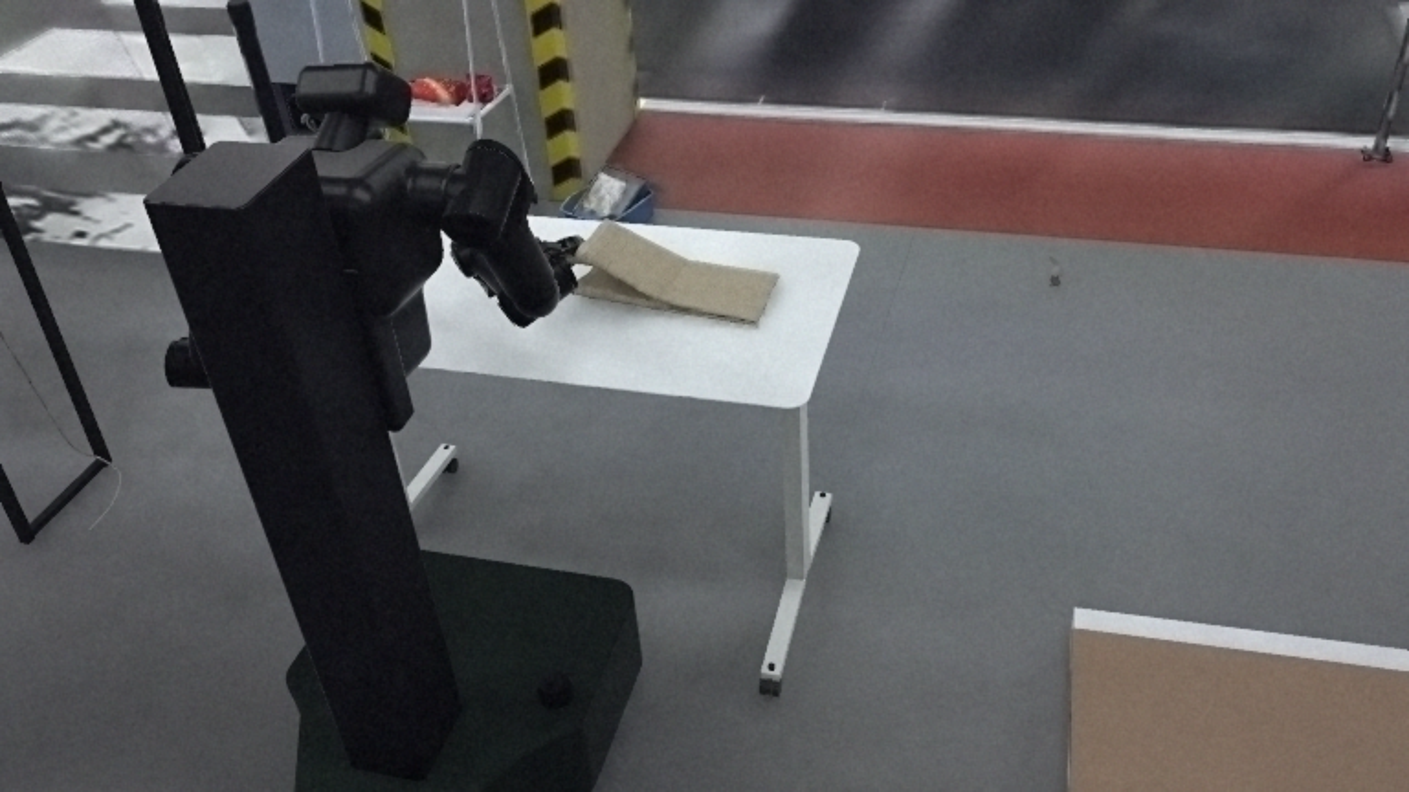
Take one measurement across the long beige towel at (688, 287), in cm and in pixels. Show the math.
Real size ≈ 39.1 cm
Edge pixels: (576, 251), (763, 312)
Size in the image = √((763 − 576)² + (312 − 251)²) = 197 px
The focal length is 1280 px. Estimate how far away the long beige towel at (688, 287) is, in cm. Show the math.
Distance = focal length × real size ÷ size in the image = 1280 × 39.1 ÷ 197 = 254.1 cm
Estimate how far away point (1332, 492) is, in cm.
315.0
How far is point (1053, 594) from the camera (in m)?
2.928
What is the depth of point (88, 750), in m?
2.737
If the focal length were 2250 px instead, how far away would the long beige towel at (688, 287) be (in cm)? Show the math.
Distance = focal length × real size ÷ size in the image = 2250 × 39.1 ÷ 197 = 446.6 cm
